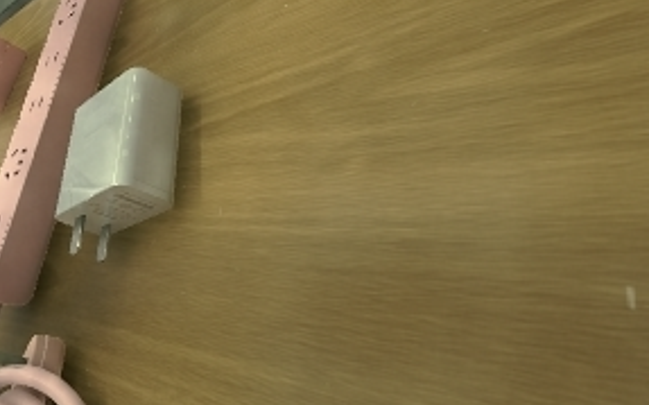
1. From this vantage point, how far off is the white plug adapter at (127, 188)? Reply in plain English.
The camera is 7.3 in from the white plug adapter at (127, 188).
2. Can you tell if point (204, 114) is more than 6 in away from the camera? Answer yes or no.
Yes.
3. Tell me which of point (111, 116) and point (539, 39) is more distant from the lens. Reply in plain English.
Point (111, 116) lies farther out.
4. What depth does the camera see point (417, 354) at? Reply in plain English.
The camera is 5.0 in from point (417, 354).
